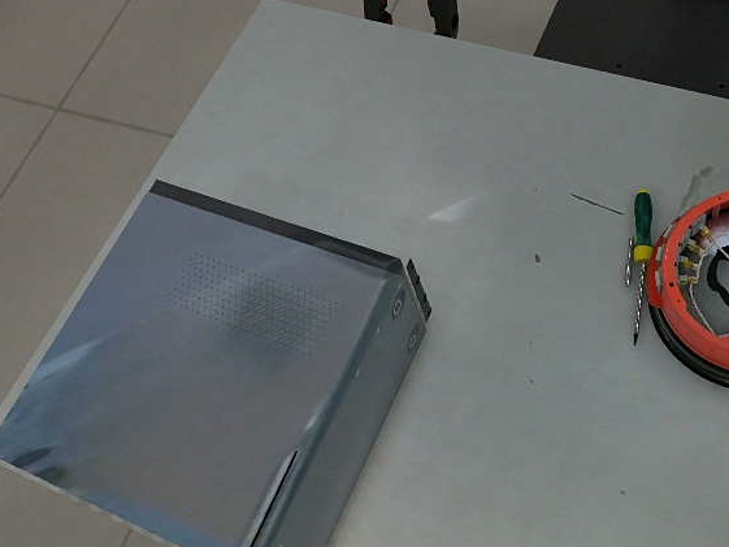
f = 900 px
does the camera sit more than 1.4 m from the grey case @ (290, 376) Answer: no
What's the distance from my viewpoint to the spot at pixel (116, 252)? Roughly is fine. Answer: The photo places the spot at pixel (116, 252) at a depth of 1.07 m.
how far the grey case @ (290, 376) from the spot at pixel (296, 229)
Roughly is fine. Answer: The vector from the grey case @ (290, 376) to the spot at pixel (296, 229) has a length of 0.18 m.
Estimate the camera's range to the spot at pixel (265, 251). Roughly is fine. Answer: The spot at pixel (265, 251) appears at a camera distance of 1.03 m.
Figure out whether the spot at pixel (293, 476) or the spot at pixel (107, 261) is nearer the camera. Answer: Of the two, the spot at pixel (107, 261) and the spot at pixel (293, 476), the one nearest the camera is the spot at pixel (293, 476).
